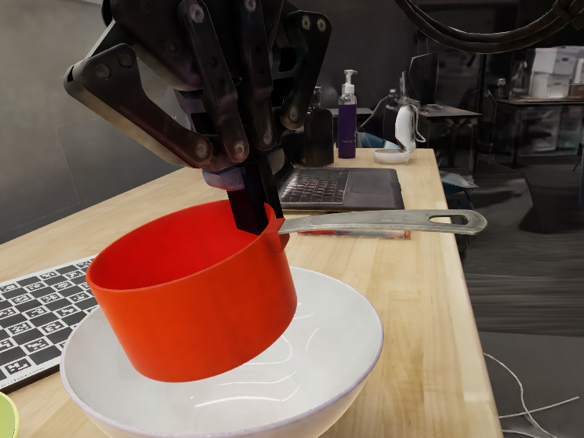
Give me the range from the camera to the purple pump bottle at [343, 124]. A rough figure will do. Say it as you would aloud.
one hundred sixteen centimetres
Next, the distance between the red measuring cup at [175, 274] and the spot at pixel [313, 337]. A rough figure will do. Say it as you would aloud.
eleven centimetres
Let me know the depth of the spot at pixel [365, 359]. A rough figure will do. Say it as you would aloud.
twenty-six centimetres
